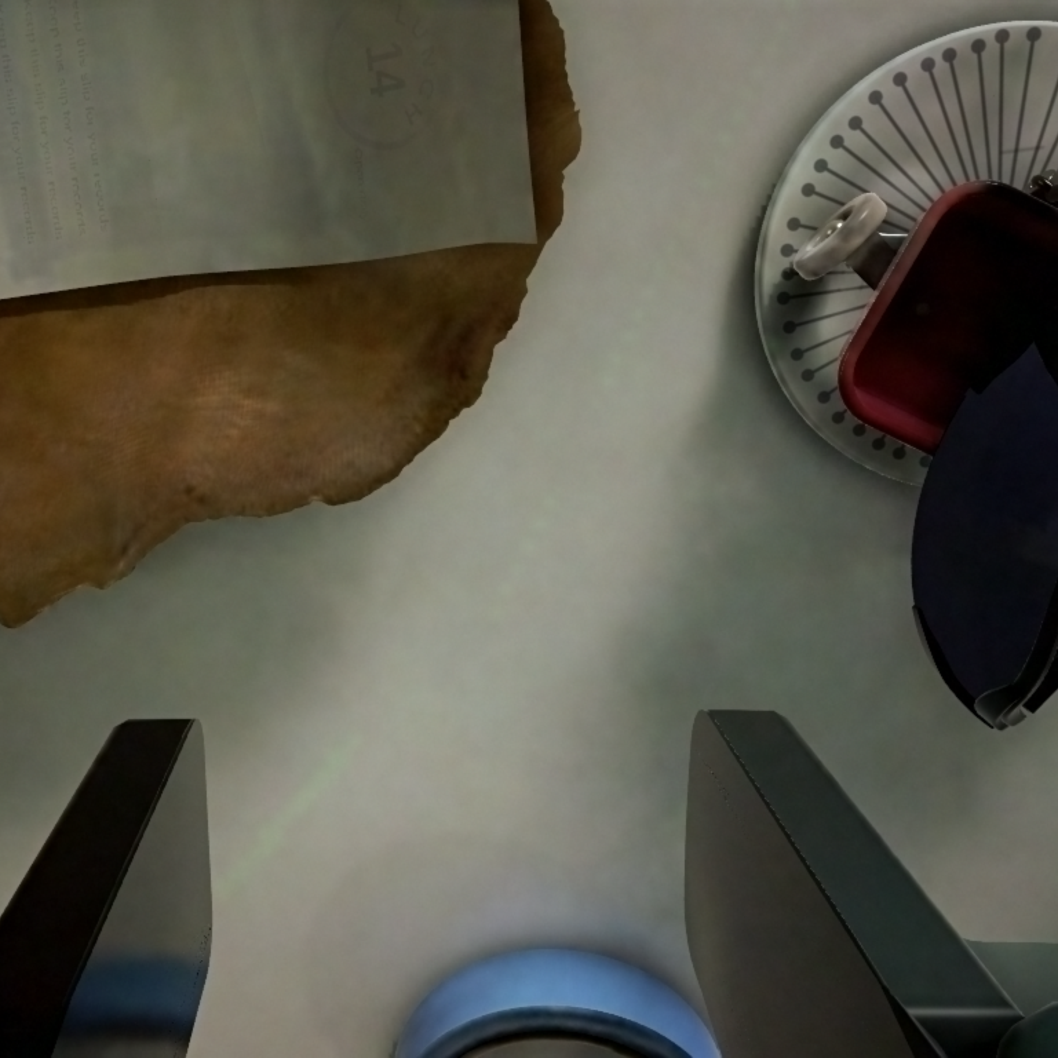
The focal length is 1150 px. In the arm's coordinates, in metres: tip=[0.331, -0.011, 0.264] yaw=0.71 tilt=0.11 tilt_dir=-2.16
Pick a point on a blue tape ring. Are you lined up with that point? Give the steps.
Blue tape ring: at (583, 1011)
Spot straight below the gripper: (503, 405)
Offset right in the picture ≈ 0.025 m
Offset up in the picture ≈ -0.155 m
Picture right, in the arm's axes = (cos(yaw), sin(yaw)) = (cos(0.71), sin(0.71)) = (0.758, 0.652)
Picture up, in the arm's axes = (-sin(yaw), cos(yaw)) = (-0.652, 0.758)
Move = offset right × picture right + offset up × picture up = 0.025 × (0.758, 0.652) + (-0.155) × (-0.652, 0.758) = (0.120, -0.101) m
New position = tip + move = (0.331, -0.011) + (0.120, -0.101) = (0.451, -0.112) m
Length of the move = √(0.120² + (-0.101)²) = 0.157 m
Lined up (within 0.02 m)? 0.157 ≥ 0.02, so no
